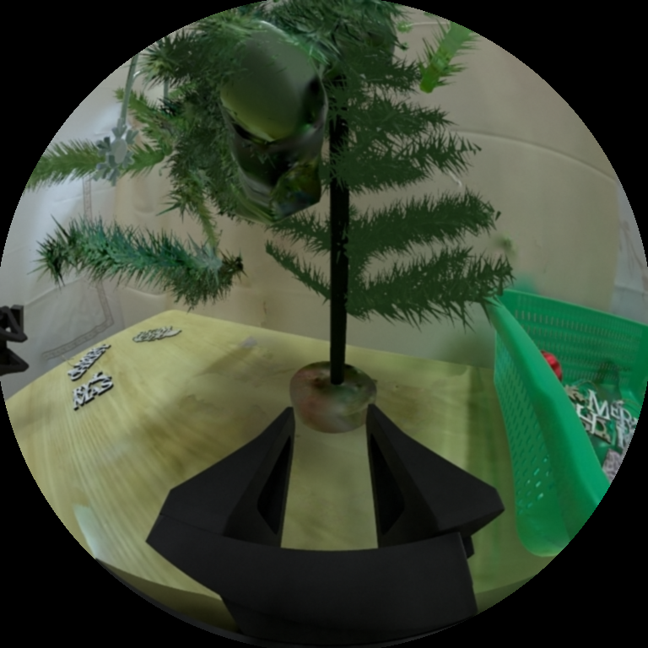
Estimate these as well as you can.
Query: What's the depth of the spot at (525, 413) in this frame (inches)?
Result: 3.7 inches
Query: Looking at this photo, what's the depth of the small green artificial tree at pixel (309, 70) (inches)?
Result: 1.7 inches
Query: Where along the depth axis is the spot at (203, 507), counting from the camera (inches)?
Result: 1.4 inches
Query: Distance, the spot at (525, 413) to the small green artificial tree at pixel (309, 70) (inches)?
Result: 7.9 inches
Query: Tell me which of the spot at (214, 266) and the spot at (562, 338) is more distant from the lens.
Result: the spot at (562, 338)
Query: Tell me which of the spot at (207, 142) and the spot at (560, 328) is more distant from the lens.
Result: the spot at (560, 328)
